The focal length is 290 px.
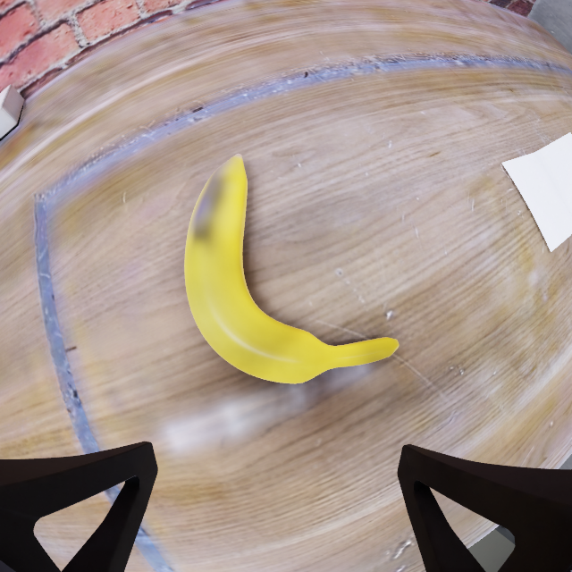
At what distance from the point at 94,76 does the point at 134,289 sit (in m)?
0.318

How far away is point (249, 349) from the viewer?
146 mm

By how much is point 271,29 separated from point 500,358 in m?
0.426

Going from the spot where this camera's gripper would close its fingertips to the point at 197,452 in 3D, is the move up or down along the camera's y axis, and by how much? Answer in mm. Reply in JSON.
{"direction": "down", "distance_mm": 50}

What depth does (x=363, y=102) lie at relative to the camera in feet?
0.737

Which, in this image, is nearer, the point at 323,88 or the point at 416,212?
the point at 416,212

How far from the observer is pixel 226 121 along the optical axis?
0.219 m

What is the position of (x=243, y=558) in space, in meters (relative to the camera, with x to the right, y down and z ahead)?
(-0.032, 0.207, 0.147)

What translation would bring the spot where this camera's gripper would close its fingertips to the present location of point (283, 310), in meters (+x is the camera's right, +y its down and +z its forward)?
(0.002, -0.047, 0.101)

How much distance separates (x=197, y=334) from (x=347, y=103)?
0.235 m

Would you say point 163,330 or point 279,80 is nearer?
point 163,330

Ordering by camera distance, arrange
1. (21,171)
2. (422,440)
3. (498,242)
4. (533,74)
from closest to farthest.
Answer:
(422,440)
(498,242)
(21,171)
(533,74)

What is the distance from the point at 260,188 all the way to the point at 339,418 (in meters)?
0.171

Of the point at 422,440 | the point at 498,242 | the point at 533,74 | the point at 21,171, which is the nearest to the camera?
the point at 422,440

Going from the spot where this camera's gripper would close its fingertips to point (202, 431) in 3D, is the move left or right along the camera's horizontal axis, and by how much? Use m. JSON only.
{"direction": "left", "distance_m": 0.052}

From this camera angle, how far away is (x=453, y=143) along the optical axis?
21.7 centimetres

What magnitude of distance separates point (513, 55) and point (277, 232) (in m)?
0.554

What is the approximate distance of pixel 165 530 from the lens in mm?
151

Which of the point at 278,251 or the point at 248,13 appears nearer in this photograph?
the point at 278,251

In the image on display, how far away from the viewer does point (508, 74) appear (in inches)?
10.00

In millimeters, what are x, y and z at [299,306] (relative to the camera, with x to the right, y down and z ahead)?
(9, 13, 187)

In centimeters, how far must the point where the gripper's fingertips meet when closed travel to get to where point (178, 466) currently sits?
12.4

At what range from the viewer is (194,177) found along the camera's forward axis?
8.16 inches

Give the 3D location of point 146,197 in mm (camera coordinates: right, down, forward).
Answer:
(-112, -70, 204)

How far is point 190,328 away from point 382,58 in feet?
1.117

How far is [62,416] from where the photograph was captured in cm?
16.8

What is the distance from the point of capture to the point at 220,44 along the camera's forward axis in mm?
248
